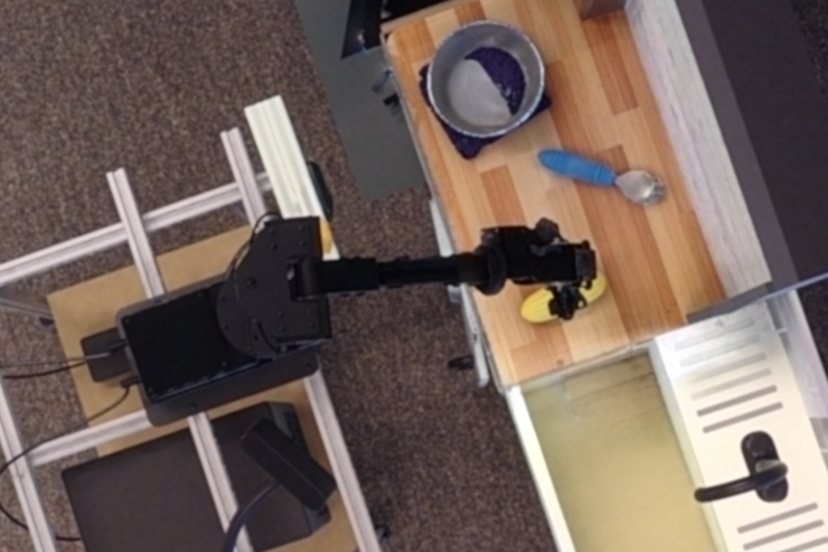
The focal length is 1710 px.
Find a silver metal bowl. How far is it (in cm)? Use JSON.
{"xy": [474, 104], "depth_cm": 176.4}
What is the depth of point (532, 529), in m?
2.280
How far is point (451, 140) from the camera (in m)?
1.769
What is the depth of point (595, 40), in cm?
176.2
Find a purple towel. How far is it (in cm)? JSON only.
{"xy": [492, 62], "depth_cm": 176.2}
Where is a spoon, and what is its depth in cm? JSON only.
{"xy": [638, 187], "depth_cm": 175.4}
